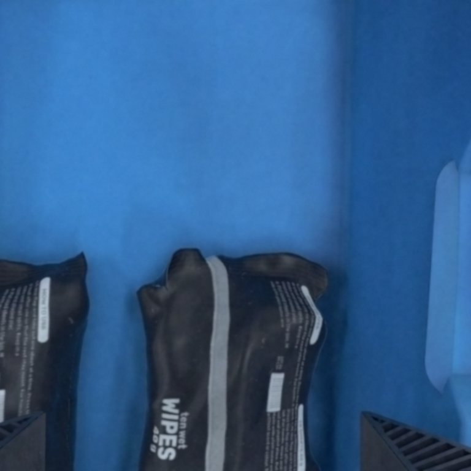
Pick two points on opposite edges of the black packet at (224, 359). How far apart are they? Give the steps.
Real size ≈ 7.0 cm
Opposite edges: (145, 359), (318, 359)
Size in pixels = 318 − 145 = 173 px
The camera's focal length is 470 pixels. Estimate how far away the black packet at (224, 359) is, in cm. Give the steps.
Distance = focal length × real size ÷ size in pixels = 470 × 7.0 ÷ 173 = 19.0 cm
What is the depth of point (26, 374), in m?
0.171
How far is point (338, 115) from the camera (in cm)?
22.0
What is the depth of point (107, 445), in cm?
20.6
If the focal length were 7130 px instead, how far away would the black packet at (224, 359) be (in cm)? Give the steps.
Distance = focal length × real size ÷ size in pixels = 7130 × 7.0 ÷ 173 = 288.5 cm
